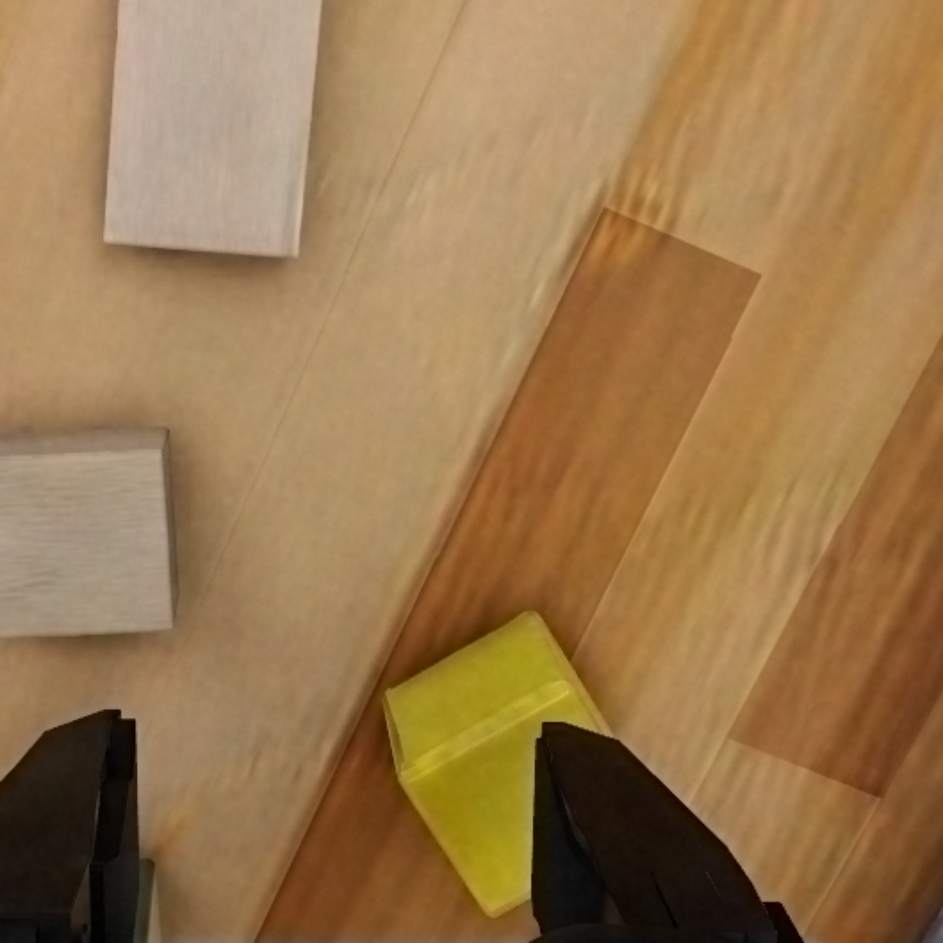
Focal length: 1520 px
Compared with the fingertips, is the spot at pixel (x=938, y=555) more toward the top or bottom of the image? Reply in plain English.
The spot at pixel (x=938, y=555) is nearer the top of the image than the fingertips.
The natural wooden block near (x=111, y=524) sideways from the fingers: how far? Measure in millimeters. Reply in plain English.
My estimate is 33 mm left.
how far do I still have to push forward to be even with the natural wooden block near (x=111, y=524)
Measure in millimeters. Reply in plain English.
Something like 42 mm.
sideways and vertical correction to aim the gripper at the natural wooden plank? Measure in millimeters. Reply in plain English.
Move 19 mm left and 100 mm up to align with the natural wooden plank.
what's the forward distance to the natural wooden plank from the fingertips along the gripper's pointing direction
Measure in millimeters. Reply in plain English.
I'd say 41 mm.
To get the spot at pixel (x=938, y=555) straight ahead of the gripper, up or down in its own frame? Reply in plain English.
For pointing at the spot at pixel (x=938, y=555), the required vertical shift in the gripper's own frame is up.
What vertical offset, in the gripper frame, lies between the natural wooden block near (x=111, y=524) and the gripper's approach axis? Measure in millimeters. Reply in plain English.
It's 23 mm up.
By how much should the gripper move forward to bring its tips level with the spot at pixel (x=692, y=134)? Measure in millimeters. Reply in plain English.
58 mm.
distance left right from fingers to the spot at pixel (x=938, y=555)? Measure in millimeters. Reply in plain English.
103 mm right or so.
